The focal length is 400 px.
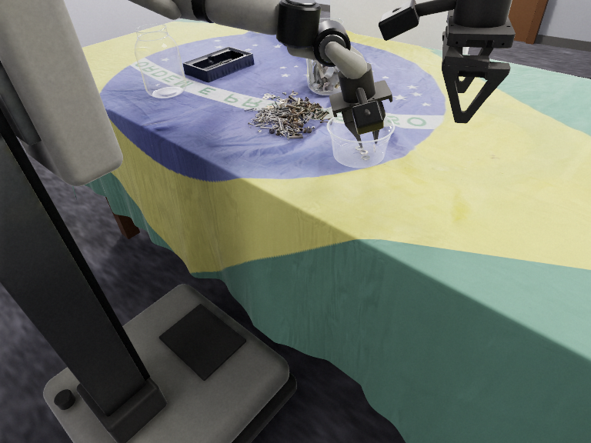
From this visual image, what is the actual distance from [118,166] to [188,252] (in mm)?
463

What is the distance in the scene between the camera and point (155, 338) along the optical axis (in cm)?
111.2

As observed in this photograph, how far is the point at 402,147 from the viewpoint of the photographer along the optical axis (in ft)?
2.568

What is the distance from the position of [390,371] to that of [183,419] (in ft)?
1.719

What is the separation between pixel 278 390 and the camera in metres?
1.035

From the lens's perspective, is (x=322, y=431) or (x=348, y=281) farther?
(x=322, y=431)

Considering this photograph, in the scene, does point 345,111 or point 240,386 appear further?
point 240,386

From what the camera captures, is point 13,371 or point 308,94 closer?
point 308,94

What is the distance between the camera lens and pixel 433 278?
534 millimetres

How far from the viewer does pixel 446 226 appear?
60.8cm

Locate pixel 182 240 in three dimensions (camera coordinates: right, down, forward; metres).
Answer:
(-0.295, 0.049, 1.049)

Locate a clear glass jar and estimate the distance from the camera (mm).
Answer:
[155,48], 948 mm

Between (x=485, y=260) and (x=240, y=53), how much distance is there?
3.107 ft

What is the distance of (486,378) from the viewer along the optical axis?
1.808 ft

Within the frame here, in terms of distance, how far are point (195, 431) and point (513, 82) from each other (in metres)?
1.134

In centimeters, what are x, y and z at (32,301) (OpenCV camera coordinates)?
(-41.2, 12.5, 62.9)

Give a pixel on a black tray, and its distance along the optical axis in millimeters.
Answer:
(210, 62), 1184 millimeters

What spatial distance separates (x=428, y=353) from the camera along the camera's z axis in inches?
24.26

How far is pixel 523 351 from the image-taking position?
0.489 m
